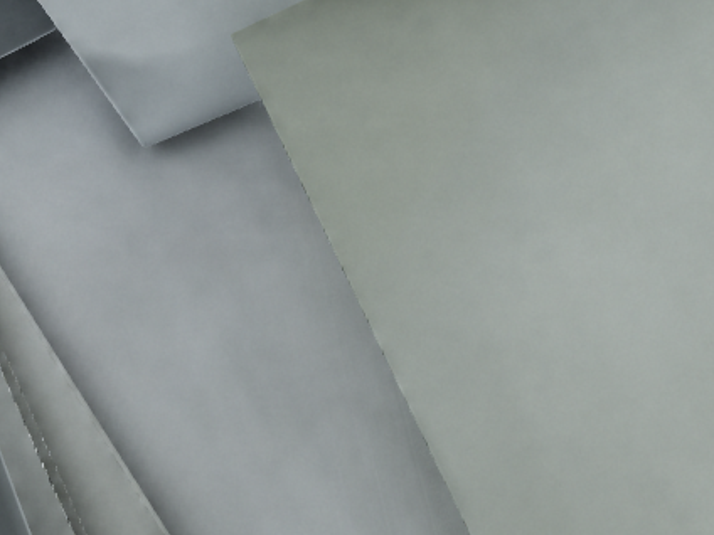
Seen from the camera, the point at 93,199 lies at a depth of 329 millimetres.
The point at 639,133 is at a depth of 244 millimetres.
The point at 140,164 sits 330 millimetres from the camera.
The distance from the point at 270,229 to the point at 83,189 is 44 millimetres.
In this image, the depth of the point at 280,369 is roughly 307 millimetres.
